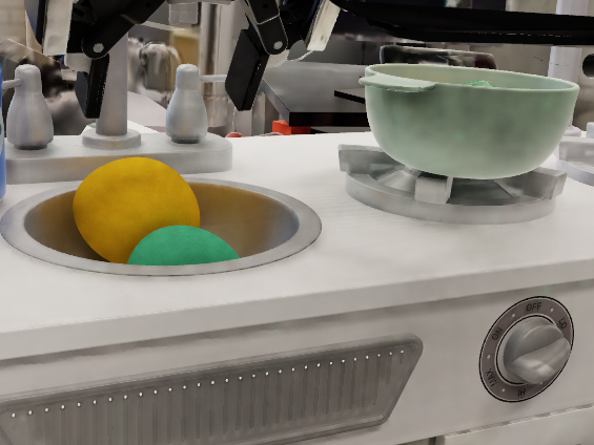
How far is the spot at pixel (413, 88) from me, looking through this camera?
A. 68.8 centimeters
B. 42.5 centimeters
B
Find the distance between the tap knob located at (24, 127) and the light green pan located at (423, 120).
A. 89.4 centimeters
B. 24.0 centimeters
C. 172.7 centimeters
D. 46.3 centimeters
B
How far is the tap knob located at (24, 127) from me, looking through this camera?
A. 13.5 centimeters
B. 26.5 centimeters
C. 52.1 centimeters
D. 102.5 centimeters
C
